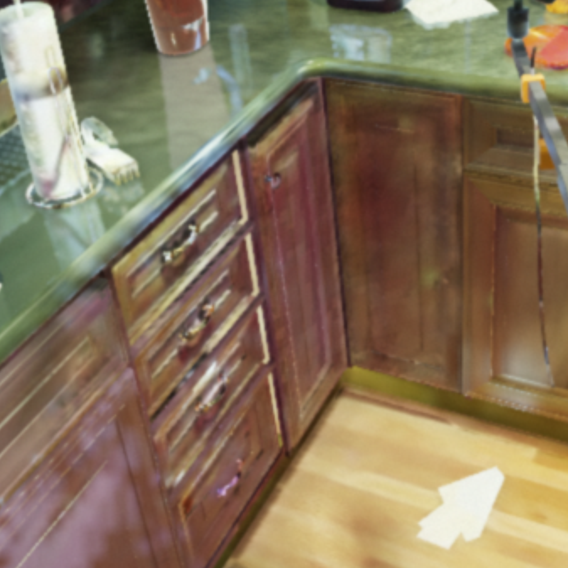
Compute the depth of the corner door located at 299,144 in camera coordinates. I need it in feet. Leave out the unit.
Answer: 6.0
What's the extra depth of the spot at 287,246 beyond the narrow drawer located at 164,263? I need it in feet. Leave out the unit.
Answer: 1.0
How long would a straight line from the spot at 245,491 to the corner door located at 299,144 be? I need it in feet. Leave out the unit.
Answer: 2.3
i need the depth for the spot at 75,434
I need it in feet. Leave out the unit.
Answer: 4.5
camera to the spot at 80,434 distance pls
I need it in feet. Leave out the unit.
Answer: 4.6
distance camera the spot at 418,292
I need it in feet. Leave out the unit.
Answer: 6.7
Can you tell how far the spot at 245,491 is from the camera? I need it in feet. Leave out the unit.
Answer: 6.5
